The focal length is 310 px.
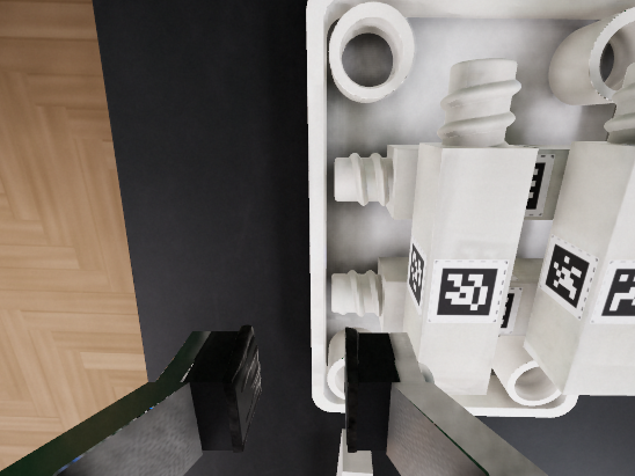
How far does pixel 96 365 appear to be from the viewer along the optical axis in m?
1.197

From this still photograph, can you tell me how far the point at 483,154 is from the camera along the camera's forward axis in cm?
9.3

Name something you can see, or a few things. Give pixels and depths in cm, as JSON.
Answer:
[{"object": "white desk leg", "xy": [607, 331], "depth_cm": 11.2}]

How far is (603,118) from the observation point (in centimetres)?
13.9

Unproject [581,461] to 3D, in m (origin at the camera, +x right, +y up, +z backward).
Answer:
(0.200, -0.169, -0.225)

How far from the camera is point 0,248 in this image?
1.052 metres

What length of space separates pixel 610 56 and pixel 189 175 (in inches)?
8.26

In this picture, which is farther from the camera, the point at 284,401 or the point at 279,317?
the point at 284,401

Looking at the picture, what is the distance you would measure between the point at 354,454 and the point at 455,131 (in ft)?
0.702

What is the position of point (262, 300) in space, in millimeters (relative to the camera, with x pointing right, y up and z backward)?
(-33, -39, -195)

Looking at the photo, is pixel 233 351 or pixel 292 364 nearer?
pixel 233 351

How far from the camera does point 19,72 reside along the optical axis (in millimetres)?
862

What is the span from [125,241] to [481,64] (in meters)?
1.130

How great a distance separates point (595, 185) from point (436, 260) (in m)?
0.064

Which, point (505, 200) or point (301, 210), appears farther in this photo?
point (301, 210)

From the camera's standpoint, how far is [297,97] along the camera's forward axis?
15.3 cm

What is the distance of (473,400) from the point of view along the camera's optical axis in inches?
6.98

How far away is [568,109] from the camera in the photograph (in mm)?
139
